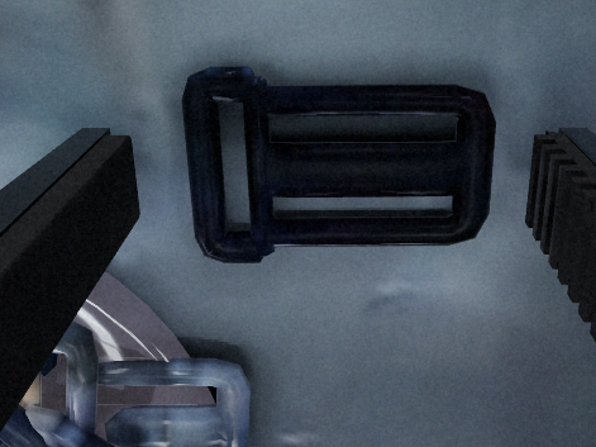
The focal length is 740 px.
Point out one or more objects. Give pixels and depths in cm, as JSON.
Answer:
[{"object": "dark plastic buckle", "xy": [304, 167], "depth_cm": 10.6}]

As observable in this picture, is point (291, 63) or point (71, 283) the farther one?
point (291, 63)

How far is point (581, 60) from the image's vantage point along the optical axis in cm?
10.2

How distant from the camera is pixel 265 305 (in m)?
0.120

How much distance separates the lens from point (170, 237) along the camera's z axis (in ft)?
0.382

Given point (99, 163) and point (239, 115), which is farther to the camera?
point (239, 115)

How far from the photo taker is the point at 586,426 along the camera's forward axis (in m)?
0.126

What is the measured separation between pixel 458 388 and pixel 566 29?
0.060 meters

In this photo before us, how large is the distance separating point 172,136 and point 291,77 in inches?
0.77

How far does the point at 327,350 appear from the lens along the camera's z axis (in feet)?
0.404

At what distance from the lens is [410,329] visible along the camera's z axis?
12.1cm

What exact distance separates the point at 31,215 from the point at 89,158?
1.7 cm

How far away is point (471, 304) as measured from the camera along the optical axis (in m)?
0.118

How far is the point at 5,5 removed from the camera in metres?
0.104

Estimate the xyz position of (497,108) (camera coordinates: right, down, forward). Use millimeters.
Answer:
(29, -17, 106)

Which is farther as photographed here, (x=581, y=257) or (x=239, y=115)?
(x=239, y=115)

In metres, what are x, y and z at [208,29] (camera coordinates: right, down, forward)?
(-0.012, -0.027, 0.104)
